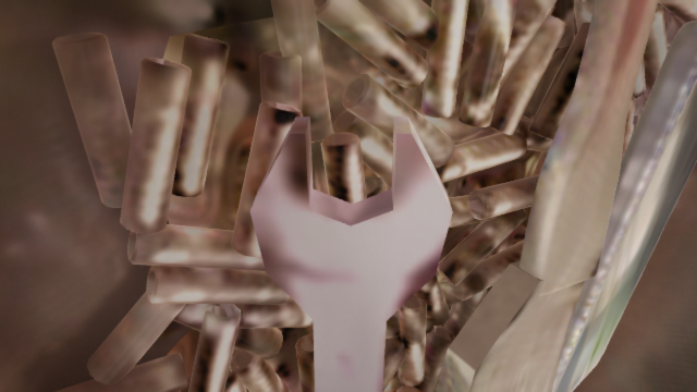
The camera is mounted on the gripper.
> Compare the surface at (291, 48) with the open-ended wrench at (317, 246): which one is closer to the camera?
the open-ended wrench at (317, 246)
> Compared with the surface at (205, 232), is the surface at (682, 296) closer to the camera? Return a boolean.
false
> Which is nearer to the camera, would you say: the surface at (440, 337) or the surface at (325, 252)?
the surface at (325, 252)
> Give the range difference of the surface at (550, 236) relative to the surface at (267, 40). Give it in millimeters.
roughly 30 mm
